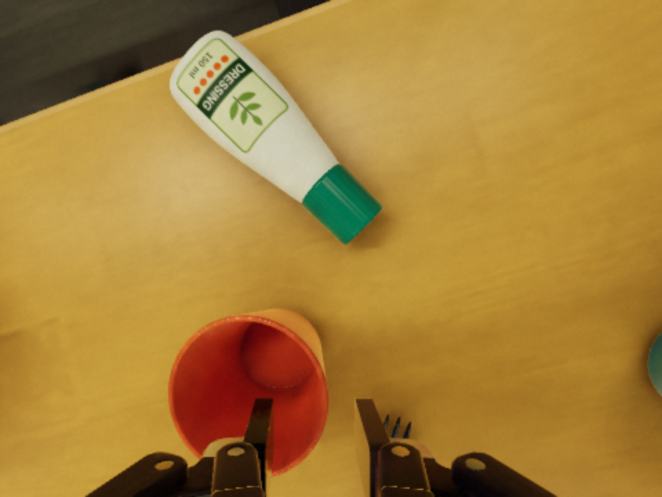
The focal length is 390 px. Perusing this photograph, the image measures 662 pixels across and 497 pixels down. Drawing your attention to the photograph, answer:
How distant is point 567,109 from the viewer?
0.254 metres

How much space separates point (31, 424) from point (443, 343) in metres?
0.306

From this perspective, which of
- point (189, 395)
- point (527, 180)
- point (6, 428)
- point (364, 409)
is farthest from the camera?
point (6, 428)

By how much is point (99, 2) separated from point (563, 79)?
1236mm

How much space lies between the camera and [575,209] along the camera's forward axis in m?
0.255

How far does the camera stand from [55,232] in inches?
10.87

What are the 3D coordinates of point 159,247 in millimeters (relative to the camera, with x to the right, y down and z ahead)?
(-122, -1, 271)

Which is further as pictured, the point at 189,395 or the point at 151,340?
the point at 151,340

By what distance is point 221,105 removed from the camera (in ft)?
0.735

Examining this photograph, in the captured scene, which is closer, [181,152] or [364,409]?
[364,409]

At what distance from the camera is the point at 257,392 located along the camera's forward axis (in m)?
0.254

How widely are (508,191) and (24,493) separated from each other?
1.337 feet

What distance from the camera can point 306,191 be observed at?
0.750 ft

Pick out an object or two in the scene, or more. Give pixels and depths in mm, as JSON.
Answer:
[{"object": "white bottle", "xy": [222, 93], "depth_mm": 223}]

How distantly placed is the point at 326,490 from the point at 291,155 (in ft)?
0.729

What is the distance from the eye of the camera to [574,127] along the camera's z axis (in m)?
0.254

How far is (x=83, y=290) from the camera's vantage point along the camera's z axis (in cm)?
27.6

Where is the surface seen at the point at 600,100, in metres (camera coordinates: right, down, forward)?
(0.163, -0.090, 0.253)
